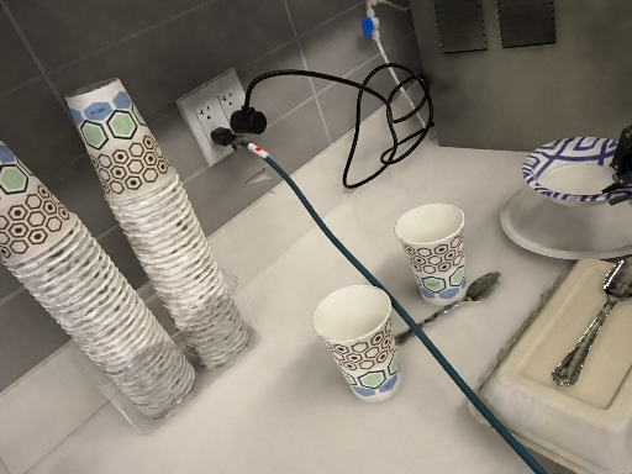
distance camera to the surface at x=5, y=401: 631 mm
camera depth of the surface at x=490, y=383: 477 mm
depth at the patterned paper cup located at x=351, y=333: 604 mm
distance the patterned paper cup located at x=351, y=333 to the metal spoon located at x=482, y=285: 198 mm
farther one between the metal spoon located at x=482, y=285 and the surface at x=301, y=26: The surface at x=301, y=26
